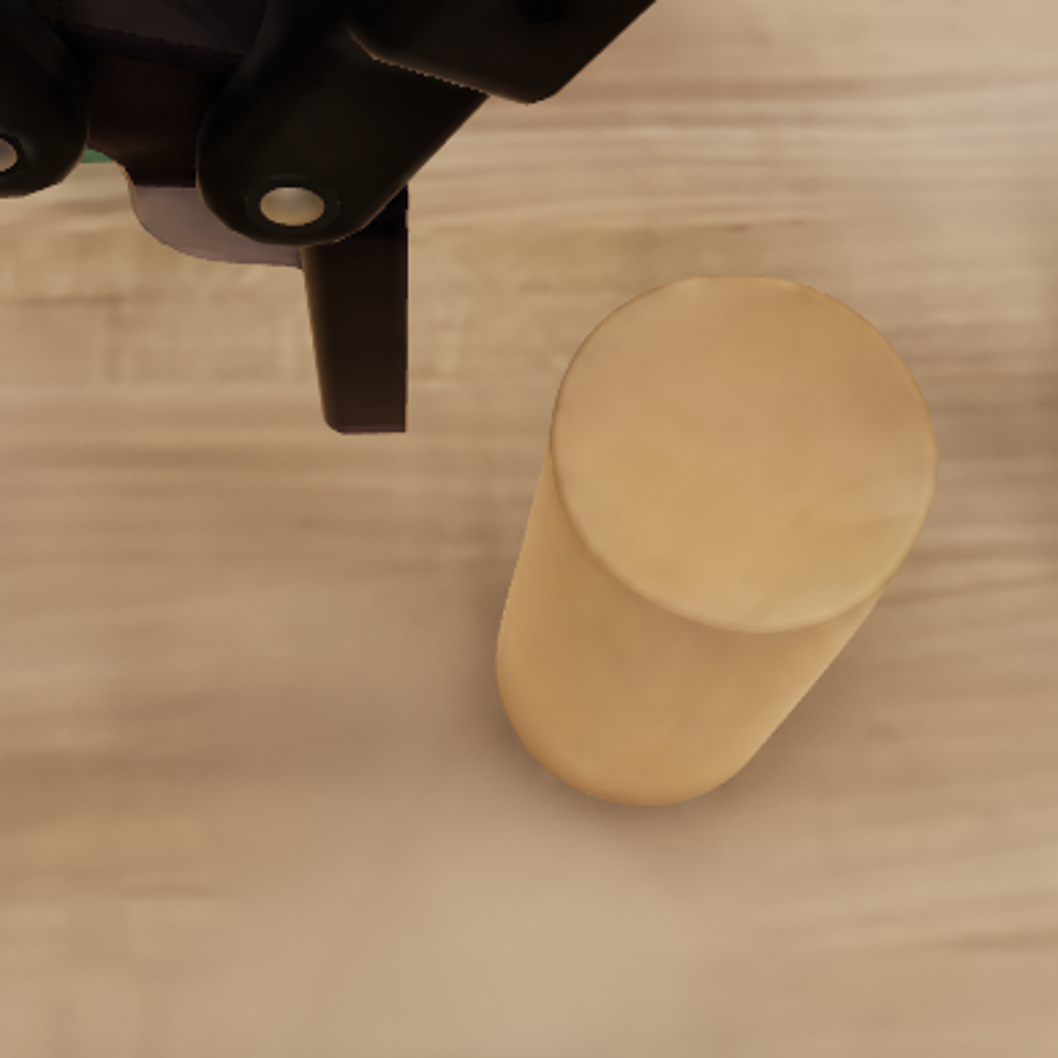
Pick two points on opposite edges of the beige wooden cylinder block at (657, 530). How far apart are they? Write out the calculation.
True size ≈ 3.7 cm
Edges: (533, 500), (886, 586)
Size in the image = √((886 - 533)² + (586 - 500)²) = 363 px
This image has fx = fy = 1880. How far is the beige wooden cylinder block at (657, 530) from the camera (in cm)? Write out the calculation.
Depth = focal length × true size / size in the image = 1880 × 3.7 / 363 = 19.2 cm
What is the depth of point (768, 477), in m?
0.18
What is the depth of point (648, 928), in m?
0.24
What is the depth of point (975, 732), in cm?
25.0
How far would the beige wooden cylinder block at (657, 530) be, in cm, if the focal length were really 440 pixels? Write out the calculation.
Depth = focal length × true size / size in the image = 440 × 3.7 / 363 = 4.5 cm
